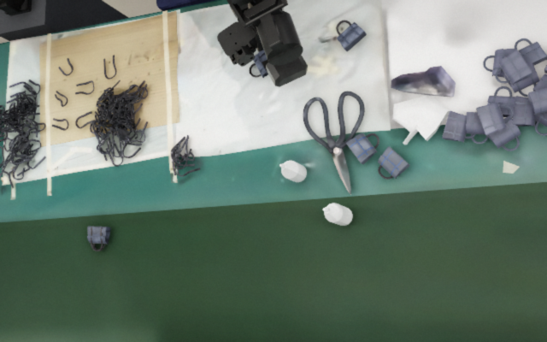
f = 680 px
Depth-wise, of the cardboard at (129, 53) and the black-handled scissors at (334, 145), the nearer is the black-handled scissors.
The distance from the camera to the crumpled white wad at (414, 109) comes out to 1113 mm.
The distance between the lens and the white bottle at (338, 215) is 1079 mm.
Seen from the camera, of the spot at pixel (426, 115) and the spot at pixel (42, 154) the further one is the spot at pixel (42, 154).
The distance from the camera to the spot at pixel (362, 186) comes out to 1141 mm.
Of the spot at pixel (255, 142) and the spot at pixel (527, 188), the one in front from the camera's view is the spot at pixel (527, 188).
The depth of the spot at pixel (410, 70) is 1142 mm.
